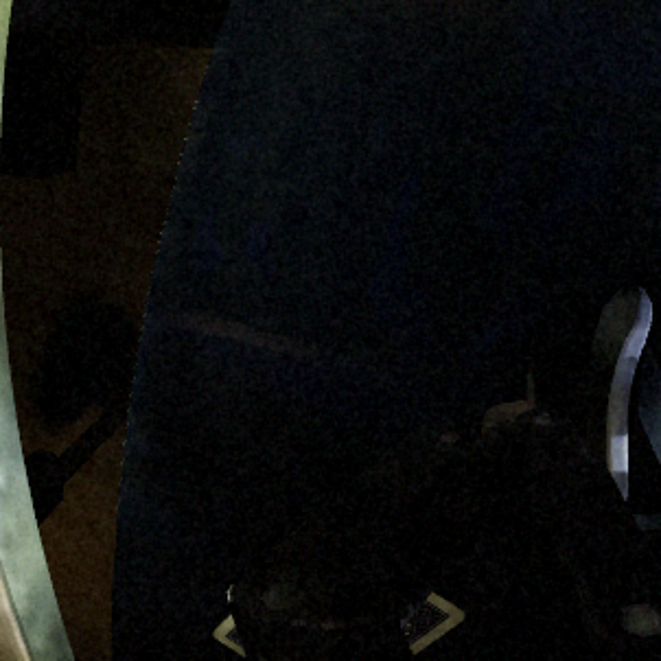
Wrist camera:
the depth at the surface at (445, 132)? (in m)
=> 0.160
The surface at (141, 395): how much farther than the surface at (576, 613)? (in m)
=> 0.136
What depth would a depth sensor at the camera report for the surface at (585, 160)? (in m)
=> 0.154
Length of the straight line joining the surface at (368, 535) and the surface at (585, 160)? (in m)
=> 0.113
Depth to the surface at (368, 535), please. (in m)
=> 0.094
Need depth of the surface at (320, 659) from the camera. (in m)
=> 0.079
